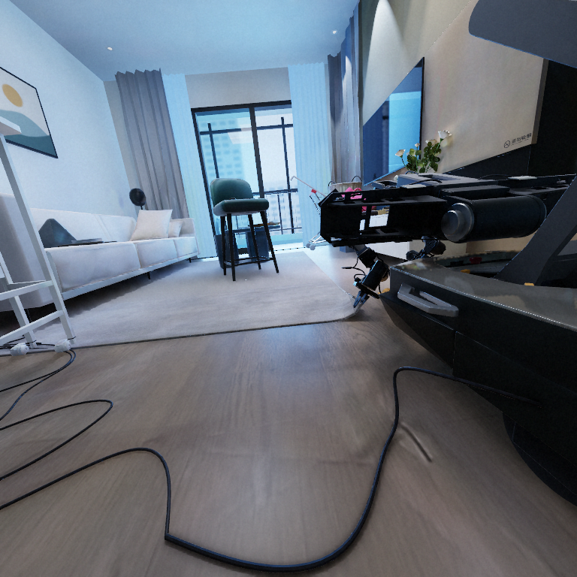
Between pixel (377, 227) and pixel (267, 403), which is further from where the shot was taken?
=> pixel (377, 227)
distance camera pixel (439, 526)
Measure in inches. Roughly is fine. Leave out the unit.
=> 12
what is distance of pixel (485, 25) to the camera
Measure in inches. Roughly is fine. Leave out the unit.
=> 19
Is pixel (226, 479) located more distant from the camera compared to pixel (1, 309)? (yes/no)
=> no
